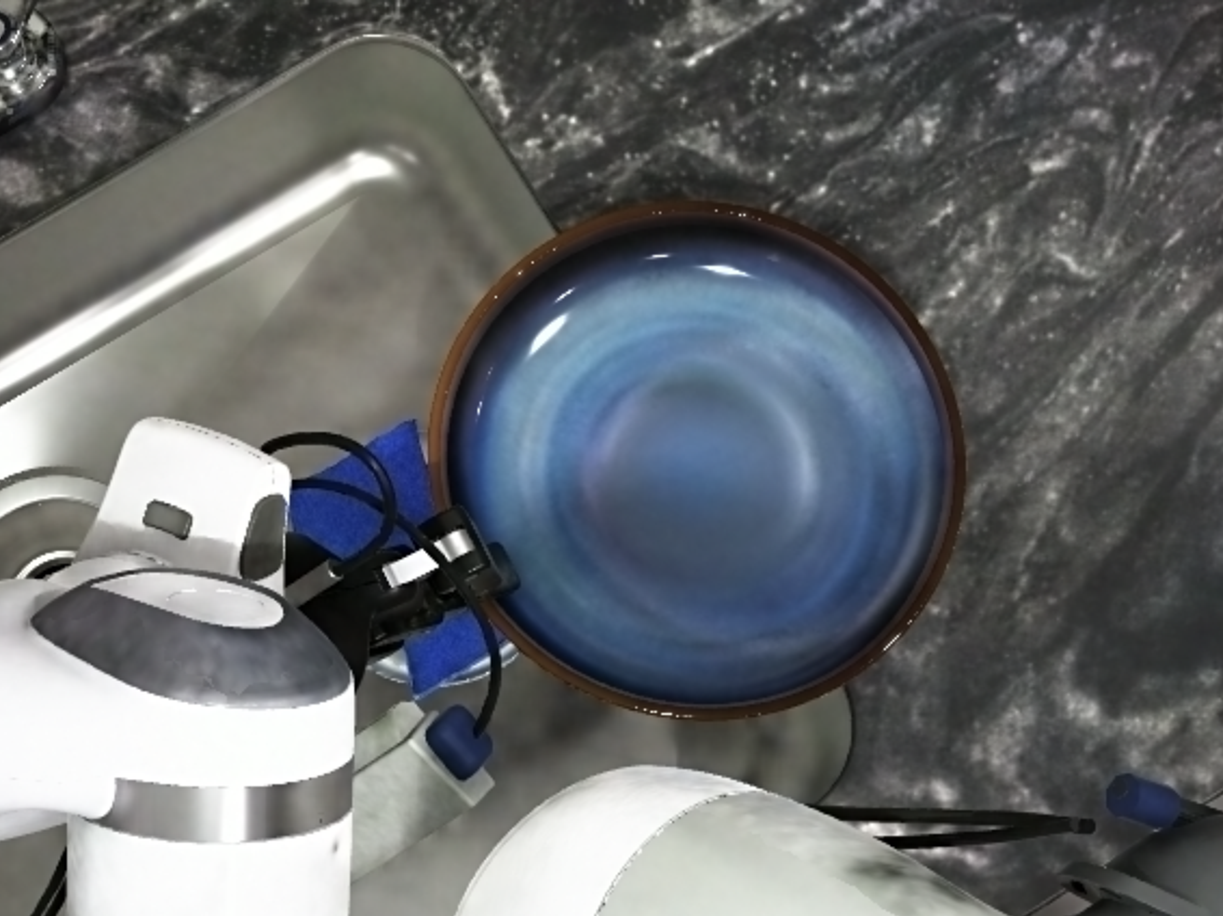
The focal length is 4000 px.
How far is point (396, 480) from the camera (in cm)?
177.8
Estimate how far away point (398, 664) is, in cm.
181.1
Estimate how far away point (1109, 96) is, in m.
1.75
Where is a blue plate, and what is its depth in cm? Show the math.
Location: (811, 459)
Endpoints: (581, 222), (818, 697)
Span in pixels = √((818 − 581)² + (697 − 222)²) = 531 px
Real span ≈ 22.1 cm
Distance = focal length × real span ÷ span in pixels = 4000 × 22.1 ÷ 531 = 166.5 cm
